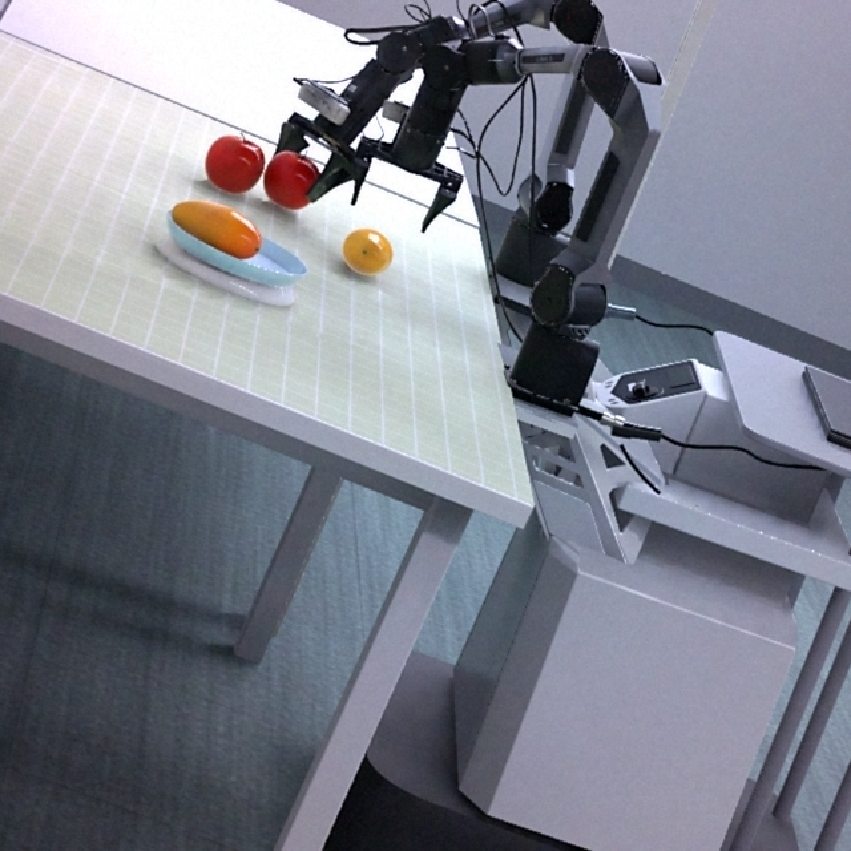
To fit around the red apple at [281, 172], the fingers should spread 0.07 m.
The photo places the white plate at [182, 255] at a depth of 3.69 m.
